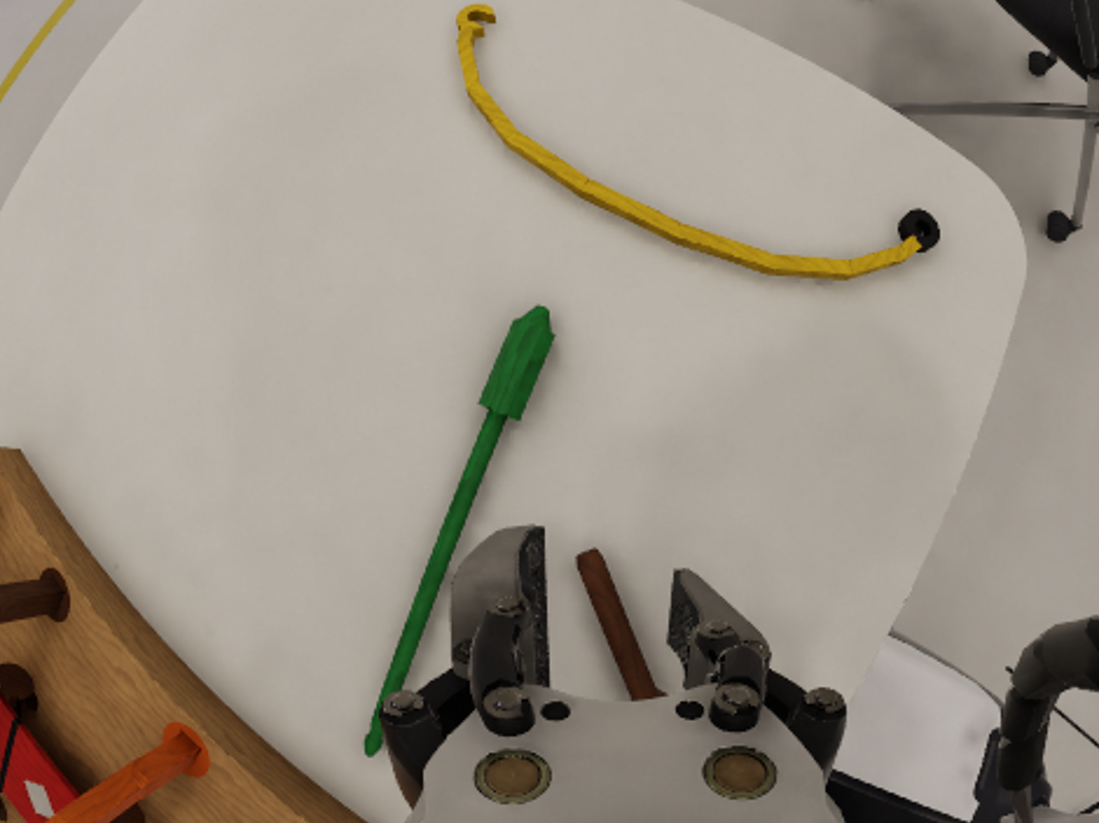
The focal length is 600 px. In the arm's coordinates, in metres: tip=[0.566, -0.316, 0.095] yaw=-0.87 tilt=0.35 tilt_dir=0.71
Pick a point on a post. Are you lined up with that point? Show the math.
Post: at (595, 562)
Going straight down, the gripper lands at: (604, 568)
Error right in the picture ~ -0.004 m
Error up in the picture ~ 0.003 m
Picture right, in the arm's axes = (cos(yaw), sin(yaw)) = (cos(-0.87), sin(-0.87)) = (0.645, -0.764)
Picture up, in the arm's axes = (-sin(yaw), cos(yaw)) = (0.764, 0.645)
Move = error right * picture right + error up * picture up = -0.004 * (0.645, -0.764) + 0.003 * (0.764, 0.645) = (0.000, 0.005) m
Goal = tip + move = (0.566, -0.316) + (0.000, 0.005) = (0.566, -0.311) m
Distance to move = sqrt(0.000**2 + 0.005**2) = 0.005 m
Lined up (within 0.02 m)? 0.005 < 0.02, so yes
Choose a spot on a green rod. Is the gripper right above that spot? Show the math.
Green rod: at (510, 368)
Going straight down, the gripper lands at: (604, 568)
Error right in the picture ~ -0.036 m
Error up in the picture ~ 0.076 m
Picture right, in the arm's axes = (cos(yaw), sin(yaw)) = (cos(-0.87), sin(-0.87)) = (0.645, -0.764)
Picture up, in the arm's axes = (-sin(yaw), cos(yaw)) = (0.764, 0.645)
Move = error right * picture right + error up * picture up = -0.036 * (0.645, -0.764) + 0.076 * (0.764, 0.645) = (0.035, 0.077) m
Goal = tip + move = (0.566, -0.316) + (0.035, 0.077) = (0.601, -0.239) m
Distance to move = sqrt(0.035**2 + 0.077**2) = 0.085 m
Lined up (within 0.02 m)? 0.085 >= 0.02, so no
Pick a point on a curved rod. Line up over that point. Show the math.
Curved rod: at (875, 260)
Going straight down, the gripper lands at: (604, 568)
Error right in the picture ~ 0.121 m
Error up in the picture ~ 0.128 m
Picture right, in the arm's axes = (cos(yaw), sin(yaw)) = (cos(-0.87), sin(-0.87)) = (0.645, -0.764)
Picture up, in the arm's axes = (-sin(yaw), cos(yaw)) = (0.764, 0.645)
Move = error right * picture right + error up * picture up = 0.121 * (0.645, -0.764) + 0.128 * (0.764, 0.645) = (0.176, -0.010) m
Goal = tip + move = (0.566, -0.316) + (0.176, -0.010) = (0.742, -0.326) m
Distance to move = sqrt(0.176**2 + (-0.010)**2) = 0.176 m
Lined up to begin with (within 0.02 m)? 0.176 >= 0.02, so no
